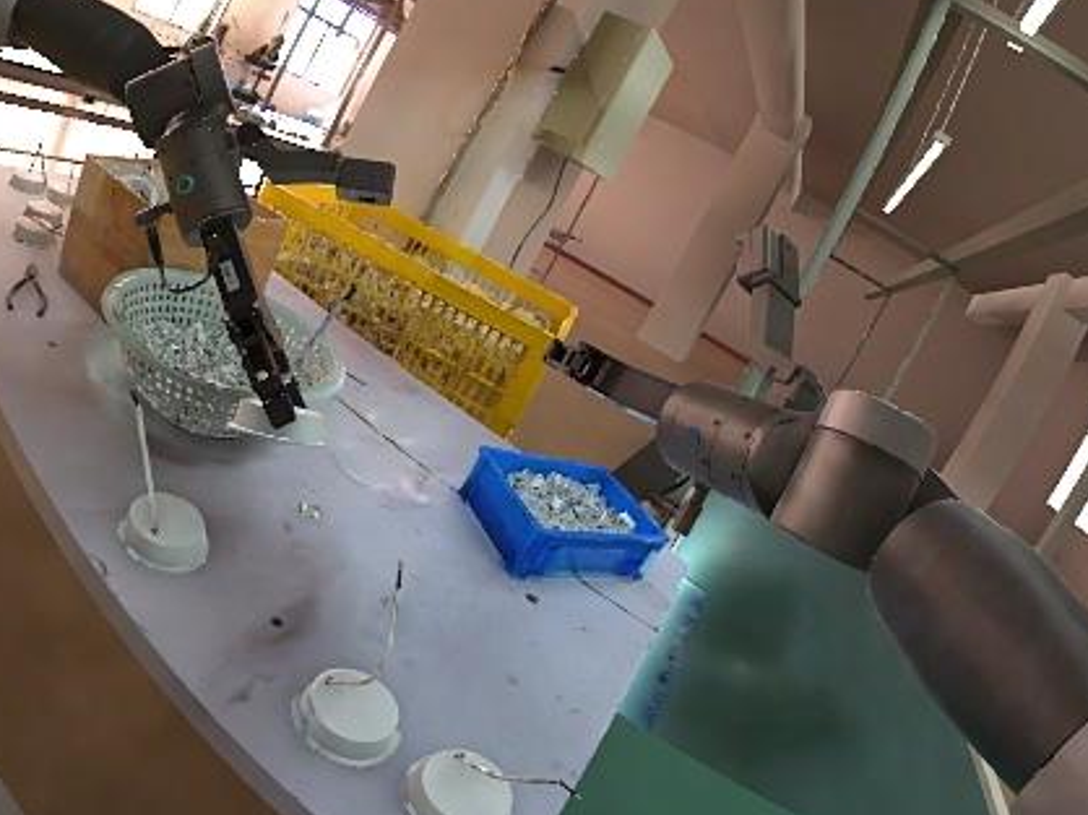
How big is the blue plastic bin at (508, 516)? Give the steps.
Physical size: about 21.7 cm
Opposite edges: (471, 508), (665, 542)
Size in the image = sqrt((665 - 471)^2 + (542 - 508)^2) = 197 px
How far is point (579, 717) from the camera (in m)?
0.446
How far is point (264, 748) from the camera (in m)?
0.289
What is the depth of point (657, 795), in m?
0.447
